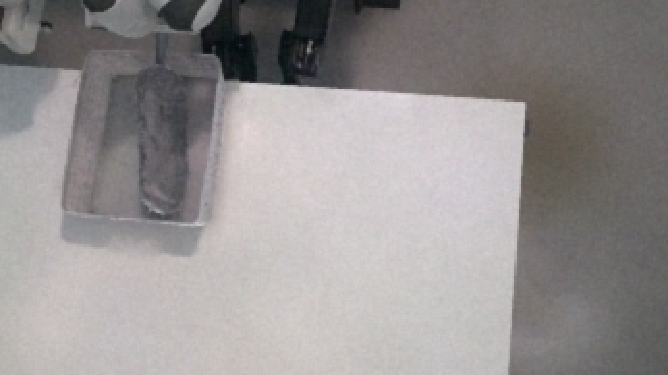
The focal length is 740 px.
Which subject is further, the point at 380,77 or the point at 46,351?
the point at 380,77

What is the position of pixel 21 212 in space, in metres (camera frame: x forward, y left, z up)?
(1.519, 0.668, -0.054)

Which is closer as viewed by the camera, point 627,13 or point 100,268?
point 100,268

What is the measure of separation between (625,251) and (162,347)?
1384 millimetres

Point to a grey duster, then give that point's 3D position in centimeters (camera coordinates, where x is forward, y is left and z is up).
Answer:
(169, 148), at (140.5, 32.0, 7.6)

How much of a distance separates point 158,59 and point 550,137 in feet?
4.270

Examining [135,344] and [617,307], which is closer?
[135,344]

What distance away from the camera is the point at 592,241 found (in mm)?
2216

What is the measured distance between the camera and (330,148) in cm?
151.5

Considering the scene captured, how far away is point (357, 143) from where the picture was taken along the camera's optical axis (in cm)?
151.4

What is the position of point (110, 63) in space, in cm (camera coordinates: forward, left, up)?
(149.4, 46.5, 26.0)

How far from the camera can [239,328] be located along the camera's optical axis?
1464mm

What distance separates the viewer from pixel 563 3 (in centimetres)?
233.1

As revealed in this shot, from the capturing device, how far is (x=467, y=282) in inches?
57.60

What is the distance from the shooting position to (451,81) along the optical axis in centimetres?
230.6

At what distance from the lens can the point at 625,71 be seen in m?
2.290

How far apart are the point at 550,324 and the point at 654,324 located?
27.2 centimetres

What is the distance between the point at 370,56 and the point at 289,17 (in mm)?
292
